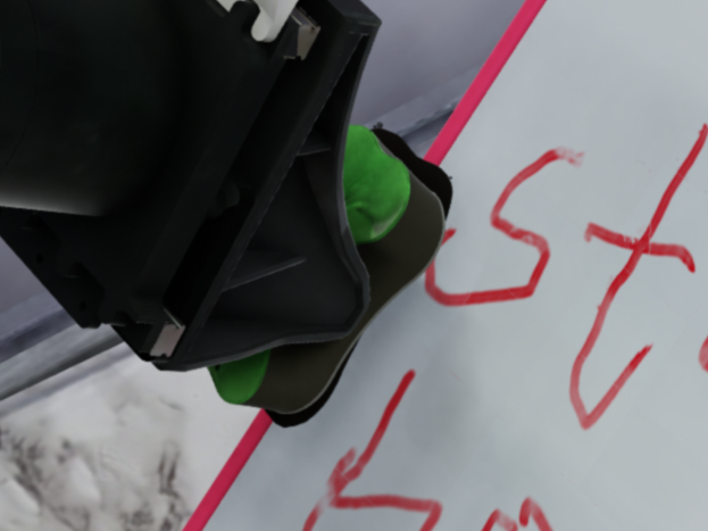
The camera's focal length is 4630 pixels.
Less than 20 inches from the camera: is that where the spot at (132, 49) is? Write 1 for yes and 0 for no. 0
need distance the spot at (196, 109) to the spot at (58, 499)
(in inches) roughly 10.5 inches
What's the camera's distance to the spot at (58, 499)? (in inches) roughly 51.2 inches
Depth reading at the spot at (660, 110)? (in inches) roughly 45.8 inches
Estimate how far from the lens the spot at (621, 492) is. (in inches) roughly 45.0 inches
What is the distance between the camera and the spot at (201, 417)? (in inches) roughly 52.1 inches
Is the spot at (196, 109) less than 26 inches out from the lens? Write 1 for yes and 0 for no. 0
distance from camera to the spot at (692, 353)? (in inches) roughly 44.8 inches
